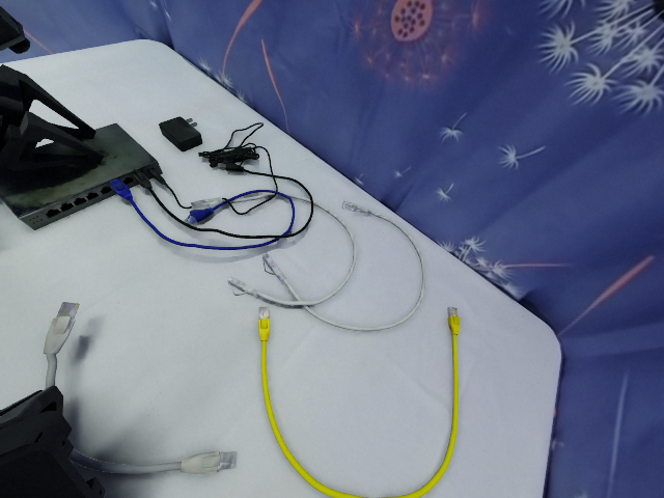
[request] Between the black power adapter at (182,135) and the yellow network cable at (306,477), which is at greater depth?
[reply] the black power adapter
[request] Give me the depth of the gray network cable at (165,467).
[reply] 21.1 cm
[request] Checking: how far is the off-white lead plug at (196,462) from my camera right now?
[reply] 21.9 cm
